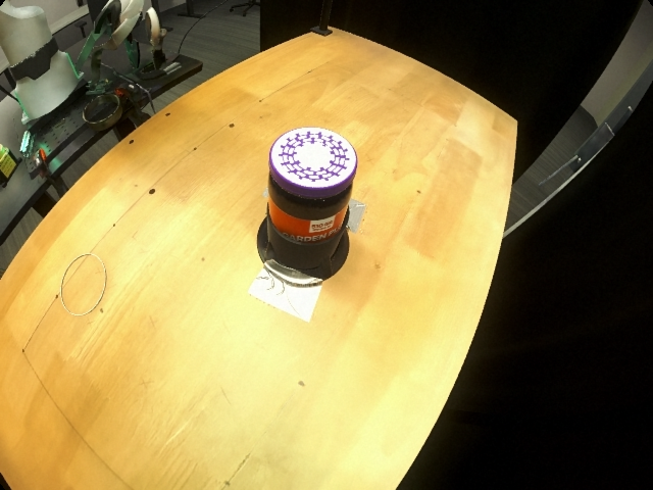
How far is the dark glass container at (298, 221) from where the picture was taken?
a) 15.3 in b) 8.5 in c) 4.7 in
b
Of the spot at (317, 240) and the spot at (197, 267), which one is farther from the camera?
a) the spot at (197, 267) b) the spot at (317, 240)
a
More than 6.8 in between the camera and the dark cylindrical holder at (306, 254)?
a) Yes b) No
a
Need depth of the spot at (384, 297) from the camera.
a) 11.8 in b) 5.7 in
a
Which one is farther, camera-wise: the spot at (343, 210) or the spot at (580, 226)?
a) the spot at (343, 210) b) the spot at (580, 226)
b
What is the distance between the camera and the spot at (335, 331)?
a) 10.9 in b) 7.1 in
a
